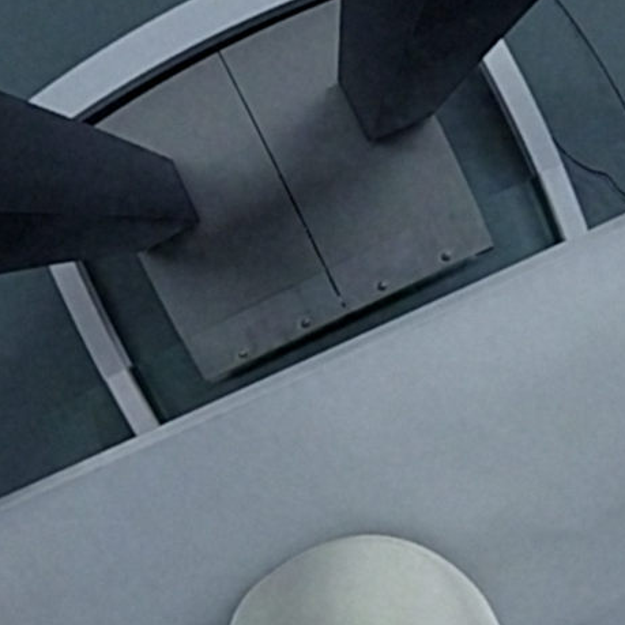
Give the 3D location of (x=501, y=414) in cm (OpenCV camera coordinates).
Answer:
(8.3, 4.4, 19.9)

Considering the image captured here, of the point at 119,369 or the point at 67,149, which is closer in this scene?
the point at 67,149

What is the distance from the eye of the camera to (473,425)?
0.20m

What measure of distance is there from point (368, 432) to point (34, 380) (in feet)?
3.67

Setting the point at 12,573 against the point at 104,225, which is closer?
the point at 12,573

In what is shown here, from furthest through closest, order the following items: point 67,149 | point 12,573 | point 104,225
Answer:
point 104,225 > point 67,149 > point 12,573

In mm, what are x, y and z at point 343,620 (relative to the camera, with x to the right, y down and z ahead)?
(10, 105, 143)

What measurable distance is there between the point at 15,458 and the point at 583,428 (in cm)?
133.5

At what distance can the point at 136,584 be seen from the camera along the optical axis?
0.22m

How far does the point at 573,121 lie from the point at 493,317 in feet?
3.21

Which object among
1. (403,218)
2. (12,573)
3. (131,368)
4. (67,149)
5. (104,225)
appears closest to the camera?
(12,573)

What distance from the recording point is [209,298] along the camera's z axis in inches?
37.96

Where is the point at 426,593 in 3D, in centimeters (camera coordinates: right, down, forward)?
(4.3, 10.6, 16.0)

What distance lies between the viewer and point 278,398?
0.20 metres

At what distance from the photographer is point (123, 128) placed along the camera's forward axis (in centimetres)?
91.2

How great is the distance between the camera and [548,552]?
0.21m

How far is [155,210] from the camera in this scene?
0.70 m

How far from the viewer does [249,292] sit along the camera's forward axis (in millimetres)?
959

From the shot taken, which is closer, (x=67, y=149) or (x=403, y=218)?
(x=67, y=149)

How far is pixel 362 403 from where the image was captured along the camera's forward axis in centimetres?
20.1

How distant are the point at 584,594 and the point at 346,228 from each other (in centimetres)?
79.1

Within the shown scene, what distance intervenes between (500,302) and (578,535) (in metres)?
0.14

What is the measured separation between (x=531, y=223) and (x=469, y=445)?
0.89 meters
